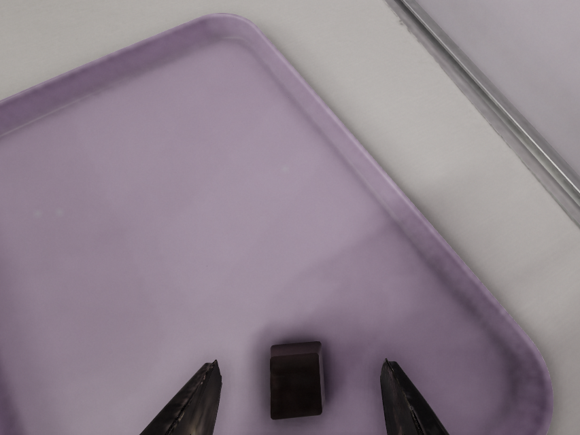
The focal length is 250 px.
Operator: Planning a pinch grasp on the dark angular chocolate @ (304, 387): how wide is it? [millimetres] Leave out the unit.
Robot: 24
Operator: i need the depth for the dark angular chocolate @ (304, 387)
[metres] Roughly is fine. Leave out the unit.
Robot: 0.10
